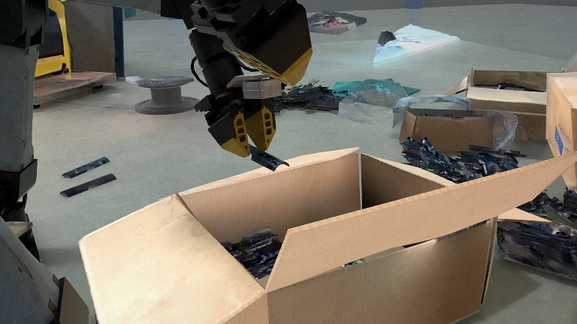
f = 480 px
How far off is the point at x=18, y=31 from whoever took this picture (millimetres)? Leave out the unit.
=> 647
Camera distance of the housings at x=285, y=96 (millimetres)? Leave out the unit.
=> 1664
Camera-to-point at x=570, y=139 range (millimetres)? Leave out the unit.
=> 779
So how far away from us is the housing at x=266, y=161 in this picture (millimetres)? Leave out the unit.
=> 675
